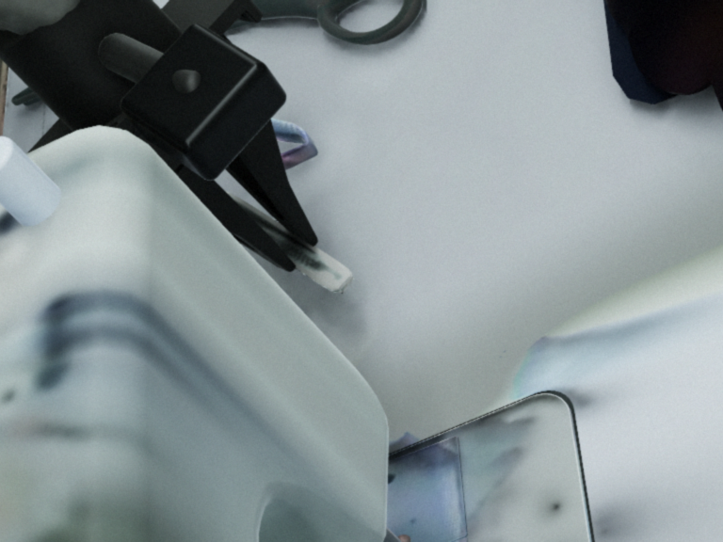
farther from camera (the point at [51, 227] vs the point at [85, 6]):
The point at [85, 6].
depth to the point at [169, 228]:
63.4 cm.
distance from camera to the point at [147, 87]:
77.3 cm.
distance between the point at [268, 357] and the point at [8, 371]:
9.4 cm.
